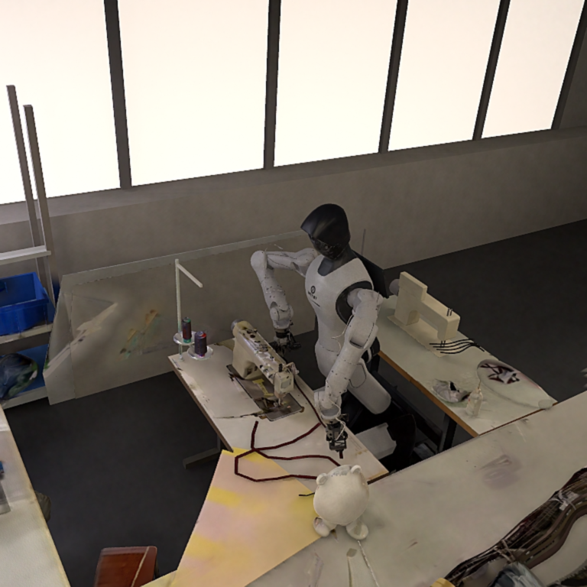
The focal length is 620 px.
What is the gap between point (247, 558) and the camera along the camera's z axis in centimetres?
223.5

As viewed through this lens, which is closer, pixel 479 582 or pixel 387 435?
pixel 479 582

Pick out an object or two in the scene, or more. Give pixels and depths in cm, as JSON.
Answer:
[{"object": "white thread stand", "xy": [180, 340], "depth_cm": 309.7}, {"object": "cream sewing machine", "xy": [264, 387], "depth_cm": 307.8}]

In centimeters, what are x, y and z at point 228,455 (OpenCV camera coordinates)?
(-28.1, 70.0, 266.5)

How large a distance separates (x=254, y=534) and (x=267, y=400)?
77.9 cm

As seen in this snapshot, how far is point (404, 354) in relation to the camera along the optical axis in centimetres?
340.0

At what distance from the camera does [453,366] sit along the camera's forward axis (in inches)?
130.98

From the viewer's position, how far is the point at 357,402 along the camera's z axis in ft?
11.182

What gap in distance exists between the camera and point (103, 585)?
238.6 centimetres

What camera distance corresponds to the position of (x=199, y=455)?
3.540 meters

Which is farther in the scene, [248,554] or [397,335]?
[397,335]

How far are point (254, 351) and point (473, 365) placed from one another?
122.2cm

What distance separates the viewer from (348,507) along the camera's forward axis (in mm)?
2238

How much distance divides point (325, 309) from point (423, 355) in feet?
2.784

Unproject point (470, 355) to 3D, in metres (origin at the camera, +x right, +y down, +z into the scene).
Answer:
(0.981, 0.341, 3.429)

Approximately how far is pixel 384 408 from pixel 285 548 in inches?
48.81

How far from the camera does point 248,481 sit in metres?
2.549

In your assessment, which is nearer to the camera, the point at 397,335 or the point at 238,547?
the point at 238,547
